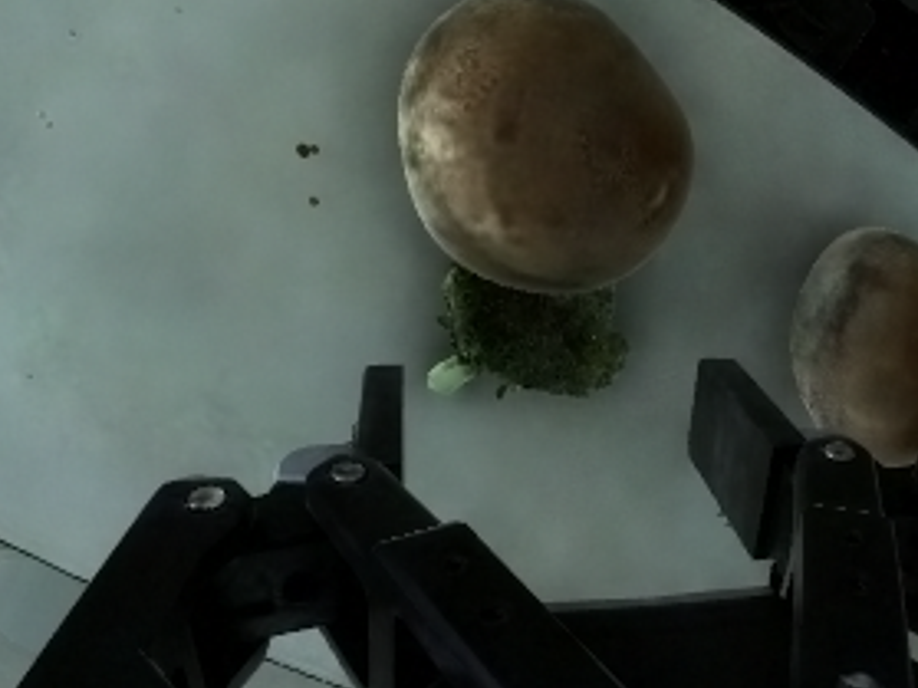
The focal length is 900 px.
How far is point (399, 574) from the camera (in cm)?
9.4
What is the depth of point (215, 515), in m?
0.111
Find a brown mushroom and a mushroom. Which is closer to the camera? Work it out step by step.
Brown mushroom: pixel (531, 116), depth ≈ 14.8 cm
Mushroom: pixel (890, 337), depth ≈ 17.1 cm
Comparison: 14.8 < 17.1
Closer to the camera: brown mushroom
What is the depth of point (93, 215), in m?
0.200
